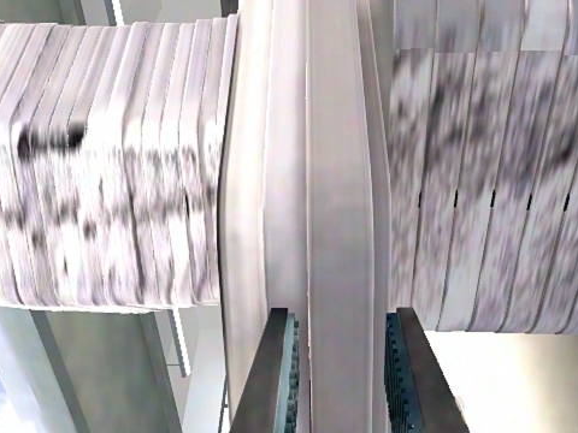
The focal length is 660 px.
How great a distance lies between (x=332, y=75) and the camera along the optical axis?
0.146 metres

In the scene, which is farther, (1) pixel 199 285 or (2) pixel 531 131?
(1) pixel 199 285

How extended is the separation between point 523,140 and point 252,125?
8.8cm

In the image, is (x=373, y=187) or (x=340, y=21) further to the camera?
(x=373, y=187)

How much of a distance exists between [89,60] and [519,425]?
0.415m

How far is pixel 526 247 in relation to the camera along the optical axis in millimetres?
234

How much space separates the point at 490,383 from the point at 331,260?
394mm

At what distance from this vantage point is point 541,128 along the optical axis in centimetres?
20.7

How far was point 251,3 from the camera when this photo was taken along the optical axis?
9.33 inches

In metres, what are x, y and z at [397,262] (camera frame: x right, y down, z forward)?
(0.041, 0.017, 0.244)

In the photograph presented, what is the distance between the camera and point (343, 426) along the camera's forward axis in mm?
134

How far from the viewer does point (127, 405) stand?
124.3 cm

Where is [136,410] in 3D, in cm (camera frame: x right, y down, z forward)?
(-29.9, 38.3, 130.6)

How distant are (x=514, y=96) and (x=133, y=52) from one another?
1.286ft

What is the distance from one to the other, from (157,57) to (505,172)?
375mm

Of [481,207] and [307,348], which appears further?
[481,207]

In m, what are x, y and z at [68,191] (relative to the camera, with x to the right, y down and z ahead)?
(-0.162, -0.018, 0.491)

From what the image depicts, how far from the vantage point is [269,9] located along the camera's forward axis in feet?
0.768

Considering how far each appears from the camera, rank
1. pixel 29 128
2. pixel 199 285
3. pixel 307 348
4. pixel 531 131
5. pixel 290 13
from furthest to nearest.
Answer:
pixel 199 285
pixel 29 128
pixel 290 13
pixel 531 131
pixel 307 348

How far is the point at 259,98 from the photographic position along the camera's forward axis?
20.2cm

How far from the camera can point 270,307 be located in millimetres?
183

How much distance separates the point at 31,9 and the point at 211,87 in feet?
1.556

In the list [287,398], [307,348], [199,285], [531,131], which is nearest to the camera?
[287,398]
